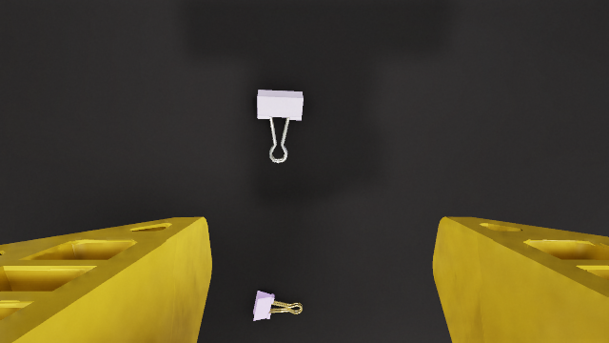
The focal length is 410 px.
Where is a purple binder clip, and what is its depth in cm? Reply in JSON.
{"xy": [285, 107], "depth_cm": 17.9}
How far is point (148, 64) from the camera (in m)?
0.174
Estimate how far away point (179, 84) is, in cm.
17.8
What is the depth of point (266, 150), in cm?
19.3
